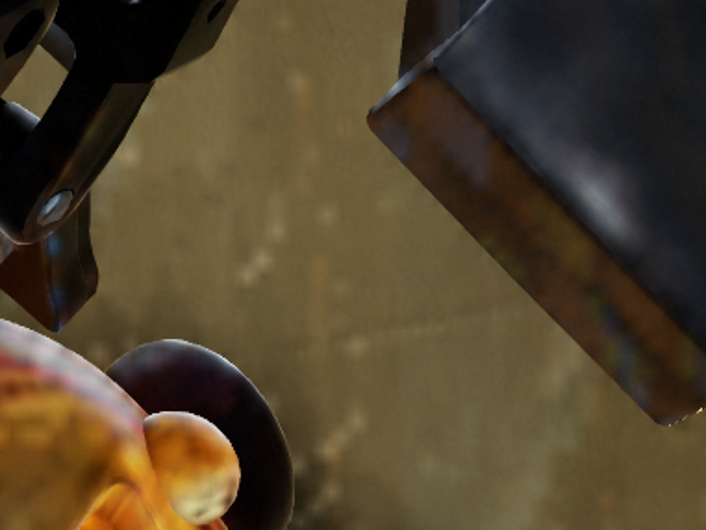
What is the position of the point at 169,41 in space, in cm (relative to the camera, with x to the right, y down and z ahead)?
(-1.8, -2.2, 53.2)

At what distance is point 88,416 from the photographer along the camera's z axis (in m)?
0.63

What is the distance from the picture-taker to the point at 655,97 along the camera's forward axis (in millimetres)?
417

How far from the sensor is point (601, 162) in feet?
1.36

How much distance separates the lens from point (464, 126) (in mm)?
418

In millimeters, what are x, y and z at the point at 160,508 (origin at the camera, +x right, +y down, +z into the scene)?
(-23, 29, 631)

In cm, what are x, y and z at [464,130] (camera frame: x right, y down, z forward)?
(0.9, -1.1, 41.8)

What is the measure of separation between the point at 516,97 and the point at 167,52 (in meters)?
0.12

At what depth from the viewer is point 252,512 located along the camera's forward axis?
66.8 centimetres

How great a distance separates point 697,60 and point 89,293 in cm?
18.3

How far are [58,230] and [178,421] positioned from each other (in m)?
0.07

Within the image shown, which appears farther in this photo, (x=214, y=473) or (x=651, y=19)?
(x=214, y=473)

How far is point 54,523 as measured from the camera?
0.62m

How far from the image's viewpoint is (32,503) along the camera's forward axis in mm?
619

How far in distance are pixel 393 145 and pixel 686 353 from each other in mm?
31

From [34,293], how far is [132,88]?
1.96 inches

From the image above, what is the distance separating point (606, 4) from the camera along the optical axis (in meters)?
0.42

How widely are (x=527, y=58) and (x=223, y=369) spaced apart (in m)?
0.25

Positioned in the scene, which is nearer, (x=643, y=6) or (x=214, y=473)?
(x=643, y=6)

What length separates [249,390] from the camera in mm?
666
